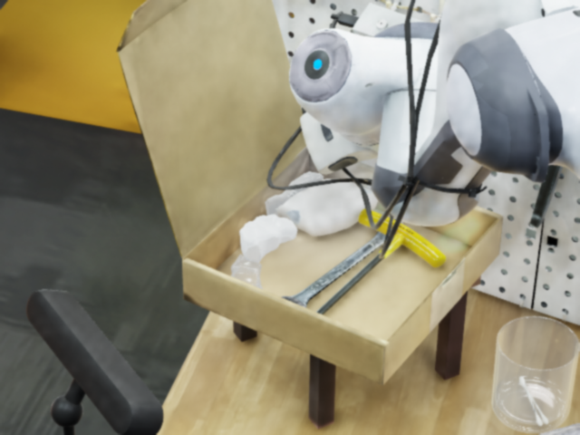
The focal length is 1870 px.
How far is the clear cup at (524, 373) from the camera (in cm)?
191.6
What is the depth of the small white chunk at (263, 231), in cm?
197.4
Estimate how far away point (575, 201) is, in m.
2.010
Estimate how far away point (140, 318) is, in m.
3.239
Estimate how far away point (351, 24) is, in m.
1.924
